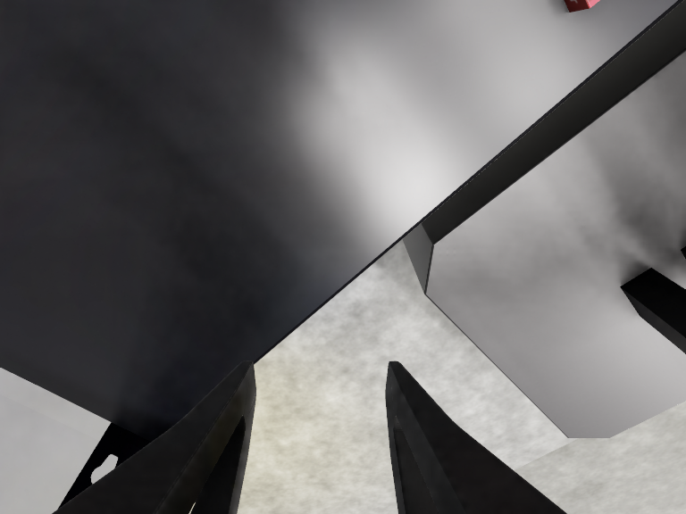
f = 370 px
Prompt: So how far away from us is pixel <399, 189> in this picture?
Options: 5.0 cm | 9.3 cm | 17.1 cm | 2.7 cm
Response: 17.1 cm

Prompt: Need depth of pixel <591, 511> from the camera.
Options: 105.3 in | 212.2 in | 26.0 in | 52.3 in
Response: 52.3 in

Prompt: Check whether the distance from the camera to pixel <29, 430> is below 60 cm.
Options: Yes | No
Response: Yes

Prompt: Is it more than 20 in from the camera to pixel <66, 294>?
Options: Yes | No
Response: No

